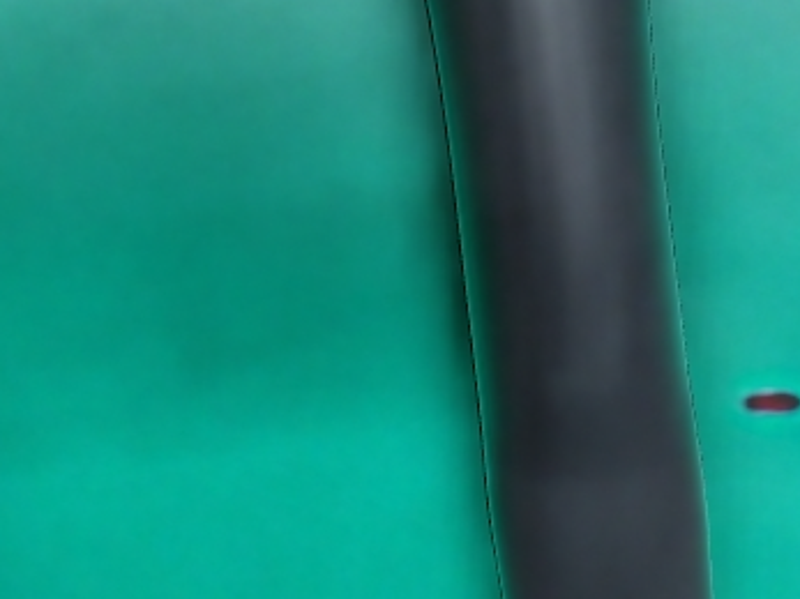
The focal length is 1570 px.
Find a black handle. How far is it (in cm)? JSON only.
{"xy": [524, 42], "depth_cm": 21.2}
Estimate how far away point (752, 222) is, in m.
0.25
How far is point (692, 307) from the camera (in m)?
0.26
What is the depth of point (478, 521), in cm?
28.6
